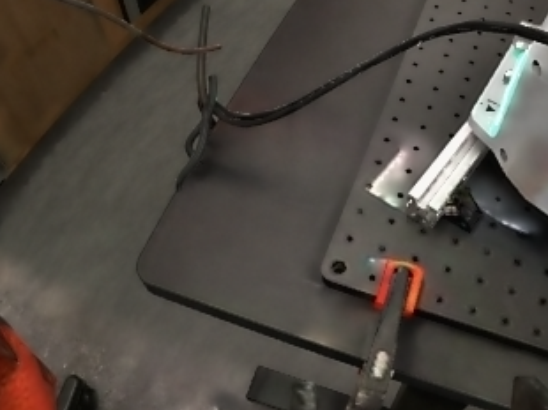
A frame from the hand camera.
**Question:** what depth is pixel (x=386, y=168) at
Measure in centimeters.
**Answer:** 45.1 cm

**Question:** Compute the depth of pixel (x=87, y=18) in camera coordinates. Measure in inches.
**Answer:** 56.0 in

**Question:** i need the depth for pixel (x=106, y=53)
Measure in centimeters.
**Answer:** 155.4 cm

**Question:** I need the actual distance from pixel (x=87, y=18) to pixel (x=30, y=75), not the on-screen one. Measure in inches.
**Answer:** 8.9 in

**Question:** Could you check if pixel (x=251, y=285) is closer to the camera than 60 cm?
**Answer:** yes

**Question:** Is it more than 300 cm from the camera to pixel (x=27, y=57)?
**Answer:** no

